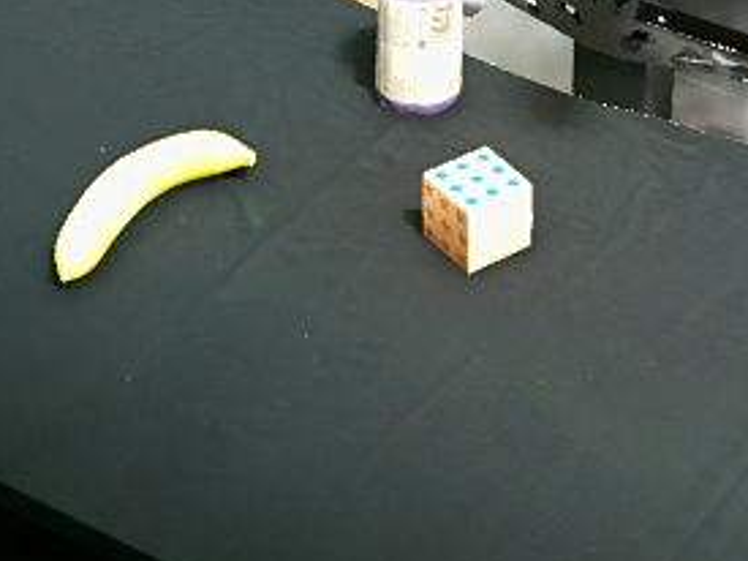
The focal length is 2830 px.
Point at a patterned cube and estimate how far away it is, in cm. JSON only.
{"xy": [474, 221], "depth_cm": 200.5}
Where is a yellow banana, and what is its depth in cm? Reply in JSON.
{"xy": [107, 191], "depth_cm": 204.2}
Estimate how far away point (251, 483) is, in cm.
185.5
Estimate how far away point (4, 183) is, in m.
2.105
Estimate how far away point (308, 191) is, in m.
2.104
